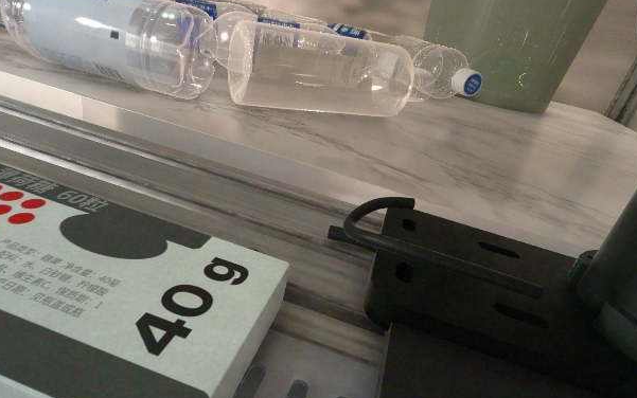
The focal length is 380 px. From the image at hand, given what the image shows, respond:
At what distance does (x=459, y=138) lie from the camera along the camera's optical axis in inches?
13.48

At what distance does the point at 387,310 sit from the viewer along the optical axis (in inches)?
4.24

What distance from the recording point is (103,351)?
70 millimetres

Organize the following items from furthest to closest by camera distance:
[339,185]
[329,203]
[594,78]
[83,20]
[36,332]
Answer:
1. [594,78]
2. [83,20]
3. [339,185]
4. [329,203]
5. [36,332]

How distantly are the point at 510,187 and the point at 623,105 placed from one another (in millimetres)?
714

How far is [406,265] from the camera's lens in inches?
4.96

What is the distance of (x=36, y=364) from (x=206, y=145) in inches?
6.82

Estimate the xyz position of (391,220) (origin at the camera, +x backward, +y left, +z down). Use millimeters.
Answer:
(-152, -29, 9)

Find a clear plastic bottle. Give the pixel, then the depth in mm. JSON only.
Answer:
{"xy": [72, 32], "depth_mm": 245}

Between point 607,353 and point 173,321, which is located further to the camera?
point 607,353

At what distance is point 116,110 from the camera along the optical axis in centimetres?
23.3

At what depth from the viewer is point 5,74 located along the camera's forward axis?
24.5 cm

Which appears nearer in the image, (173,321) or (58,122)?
(173,321)

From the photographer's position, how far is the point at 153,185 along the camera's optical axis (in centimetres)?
16.0

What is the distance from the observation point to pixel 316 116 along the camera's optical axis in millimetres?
306

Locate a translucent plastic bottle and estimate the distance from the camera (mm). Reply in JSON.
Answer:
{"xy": [353, 83], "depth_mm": 292}

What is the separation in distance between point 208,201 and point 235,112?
0.130 metres

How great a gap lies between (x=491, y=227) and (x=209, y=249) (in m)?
0.153

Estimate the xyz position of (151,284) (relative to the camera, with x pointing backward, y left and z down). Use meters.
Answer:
(-0.088, 0.039, 0.020)
